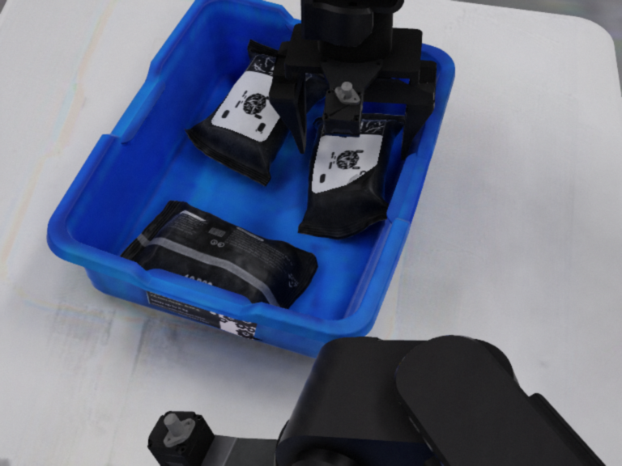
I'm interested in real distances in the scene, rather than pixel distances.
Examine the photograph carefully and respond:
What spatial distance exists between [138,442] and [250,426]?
0.256 feet

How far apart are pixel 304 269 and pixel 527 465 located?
0.42 m

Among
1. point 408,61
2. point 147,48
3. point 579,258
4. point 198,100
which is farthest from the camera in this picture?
point 147,48

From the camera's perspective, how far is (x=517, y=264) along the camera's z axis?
2.623 ft

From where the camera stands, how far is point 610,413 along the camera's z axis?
0.72 metres

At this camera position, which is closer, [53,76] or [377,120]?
[377,120]

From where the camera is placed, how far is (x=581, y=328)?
763 mm

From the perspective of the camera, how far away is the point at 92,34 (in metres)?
0.94

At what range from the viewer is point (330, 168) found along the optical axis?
2.626 feet

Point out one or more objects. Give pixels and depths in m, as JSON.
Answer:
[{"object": "black packet", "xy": [244, 133], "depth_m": 0.819}]

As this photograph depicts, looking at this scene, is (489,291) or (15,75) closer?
(489,291)

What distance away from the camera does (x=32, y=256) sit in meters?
0.77

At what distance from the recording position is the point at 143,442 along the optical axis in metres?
0.67

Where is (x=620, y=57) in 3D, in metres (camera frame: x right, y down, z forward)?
(0.689, -0.390, 2.186)

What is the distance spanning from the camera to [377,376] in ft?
1.44

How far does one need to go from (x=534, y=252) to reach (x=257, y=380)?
10.19 inches

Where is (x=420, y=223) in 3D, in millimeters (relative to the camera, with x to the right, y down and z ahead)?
(92, -8, 820)

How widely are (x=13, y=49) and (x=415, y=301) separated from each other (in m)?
0.45
